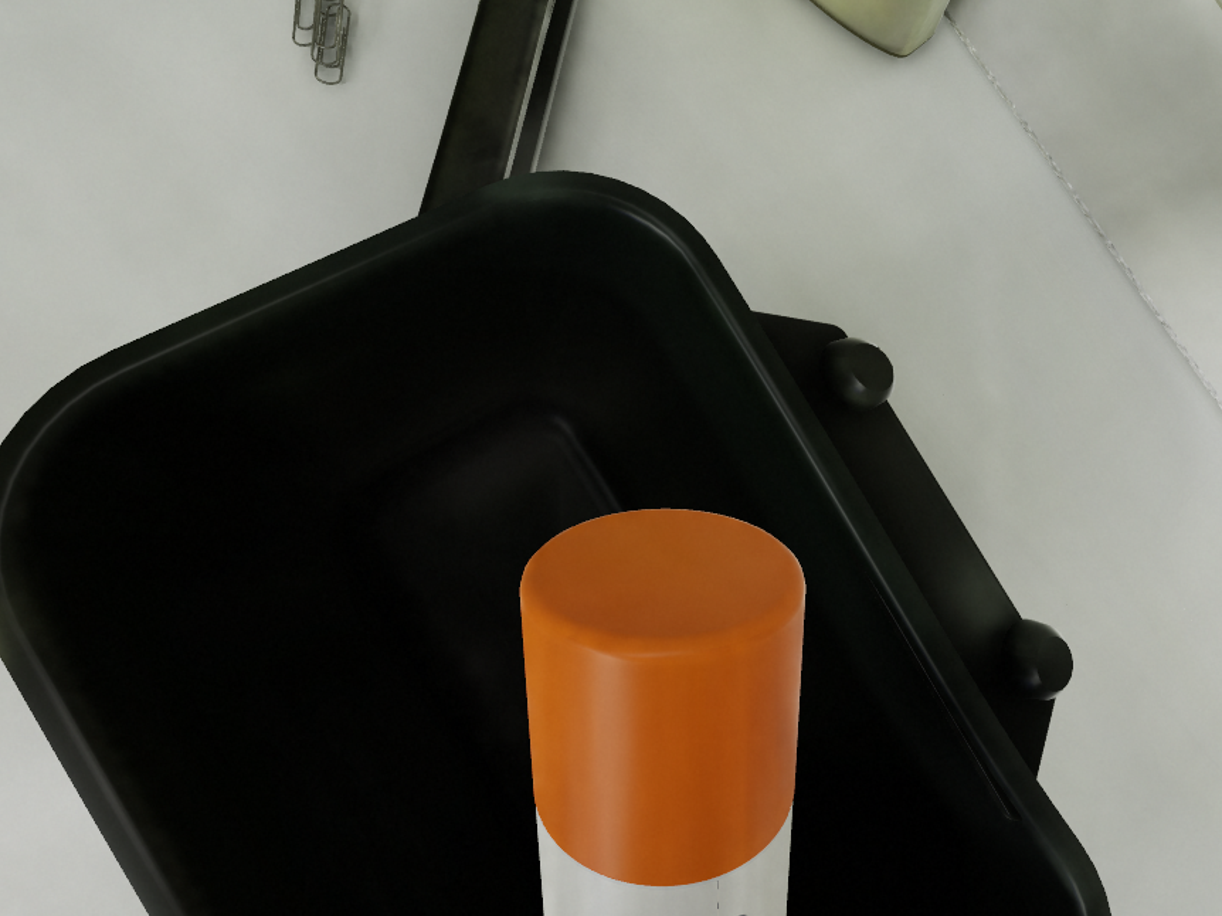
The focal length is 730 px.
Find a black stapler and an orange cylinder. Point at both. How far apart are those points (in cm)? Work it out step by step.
Black stapler: at (503, 48), depth ≈ 25.7 cm
Orange cylinder: at (632, 749), depth ≈ 5.9 cm
Offset in the image plane ≈ 16.9 cm
Depth offset = 25.7 − 5.9 = 19.8 cm
Distance = √(offset in the image plane² + depth offset²) = √(16.9² + 19.8²) = 26.0 cm
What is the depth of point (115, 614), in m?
0.118
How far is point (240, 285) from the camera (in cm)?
27.0
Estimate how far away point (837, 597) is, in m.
0.153
